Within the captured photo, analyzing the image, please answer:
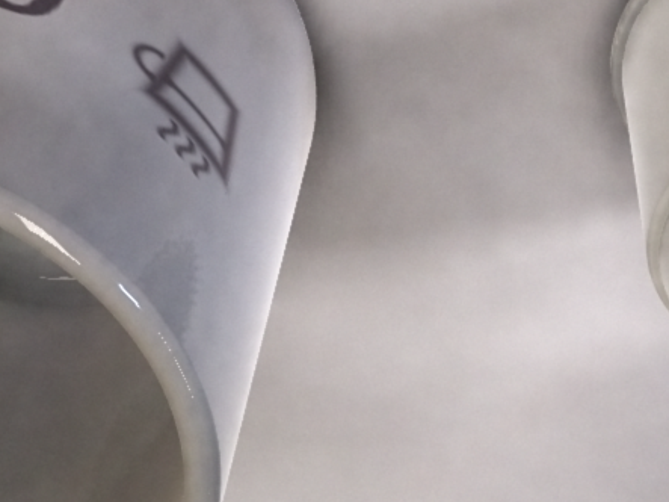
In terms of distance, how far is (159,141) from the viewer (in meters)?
0.209

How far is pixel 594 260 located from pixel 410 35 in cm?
5.0

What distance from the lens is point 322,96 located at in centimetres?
28.1

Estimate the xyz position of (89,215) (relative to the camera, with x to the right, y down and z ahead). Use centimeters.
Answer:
(-2.6, -0.4, 18.9)

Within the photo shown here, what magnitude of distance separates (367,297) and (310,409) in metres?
0.026

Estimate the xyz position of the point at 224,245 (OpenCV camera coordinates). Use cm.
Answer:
(-1.3, -0.1, 21.2)

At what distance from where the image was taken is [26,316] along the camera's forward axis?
292 mm

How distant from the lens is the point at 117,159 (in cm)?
19.9

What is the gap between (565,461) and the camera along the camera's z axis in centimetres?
31.5

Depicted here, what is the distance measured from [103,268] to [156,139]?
1.07 inches

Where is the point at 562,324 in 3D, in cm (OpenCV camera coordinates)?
(3.9, 1.2, 30.0)

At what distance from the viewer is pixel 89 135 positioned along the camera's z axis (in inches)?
7.83

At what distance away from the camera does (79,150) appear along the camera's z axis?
0.196 meters

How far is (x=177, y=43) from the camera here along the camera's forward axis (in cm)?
22.7

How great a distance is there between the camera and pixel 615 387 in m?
0.306
